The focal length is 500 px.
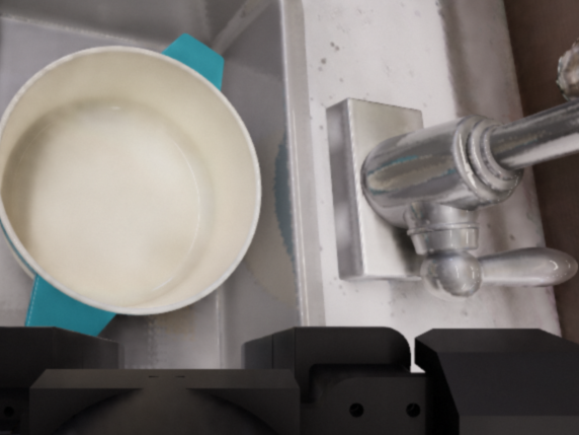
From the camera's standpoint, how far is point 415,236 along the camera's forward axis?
237 mm

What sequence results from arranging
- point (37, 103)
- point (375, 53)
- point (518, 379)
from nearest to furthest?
point (518, 379), point (37, 103), point (375, 53)

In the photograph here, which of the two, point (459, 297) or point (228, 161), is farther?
point (228, 161)

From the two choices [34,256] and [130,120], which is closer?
[34,256]

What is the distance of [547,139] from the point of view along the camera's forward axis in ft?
0.643

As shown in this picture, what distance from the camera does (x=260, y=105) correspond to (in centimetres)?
27.4

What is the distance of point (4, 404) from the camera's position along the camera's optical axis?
10.8cm

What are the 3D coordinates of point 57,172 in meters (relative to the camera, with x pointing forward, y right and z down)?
(0.248, -0.123, -0.024)

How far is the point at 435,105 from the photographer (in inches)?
12.62

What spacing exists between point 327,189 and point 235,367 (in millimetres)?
108

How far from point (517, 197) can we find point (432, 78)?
9.2 cm

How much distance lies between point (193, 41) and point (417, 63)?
0.143 m

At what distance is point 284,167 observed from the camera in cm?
25.5

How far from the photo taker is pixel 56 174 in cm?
24.8

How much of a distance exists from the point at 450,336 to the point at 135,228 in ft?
0.618

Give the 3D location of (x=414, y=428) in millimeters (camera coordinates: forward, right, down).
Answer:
(114, 25, 44)

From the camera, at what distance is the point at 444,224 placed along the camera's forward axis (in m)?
0.228
